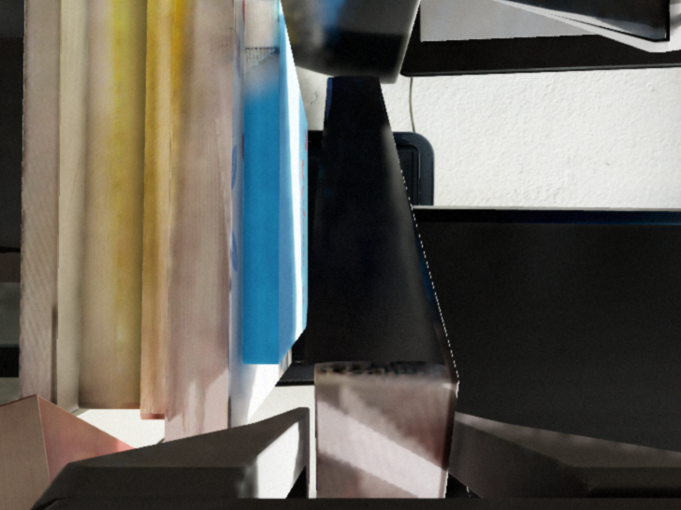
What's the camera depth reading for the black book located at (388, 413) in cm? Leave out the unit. 10.0
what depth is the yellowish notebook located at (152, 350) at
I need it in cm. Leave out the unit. 23.1
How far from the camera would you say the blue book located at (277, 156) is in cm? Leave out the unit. 25.9
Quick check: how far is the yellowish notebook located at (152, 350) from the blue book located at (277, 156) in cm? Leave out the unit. 9.4
